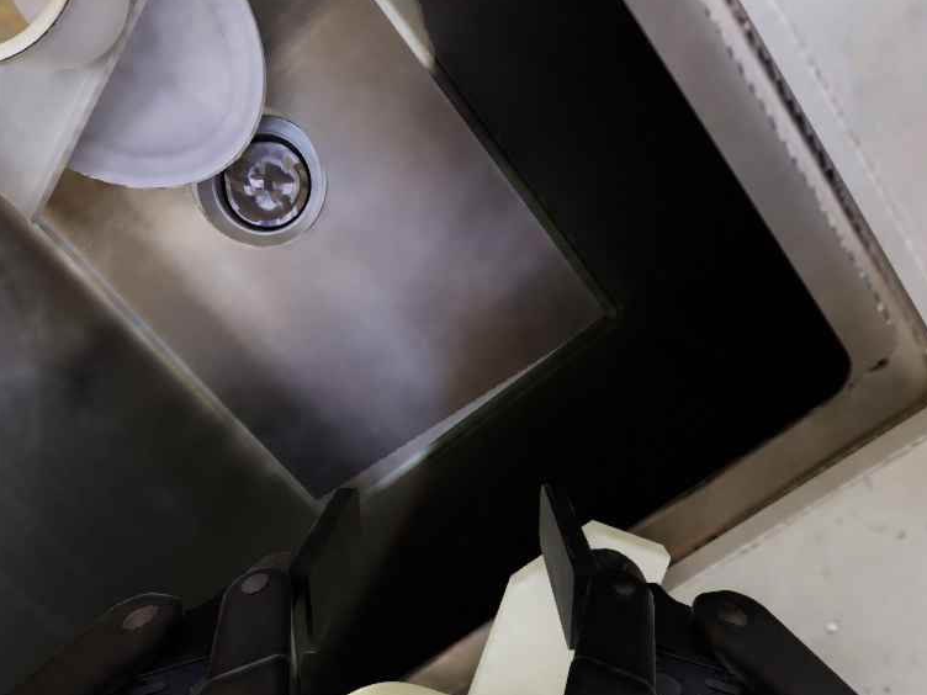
Question: Quick one: lateral offset from the jaws to the surface at 14,70? No need to be exact.
Answer: 12in left

Question: Left/right offset of the surface at 298,466 with respect to the end effector? No need to be exact.
Answer: 6in left

Question: Across and up/down, how far is the surface at 502,189 from where the TCP is pointing? No need to be exact.
Answer: 1in right, 6in up

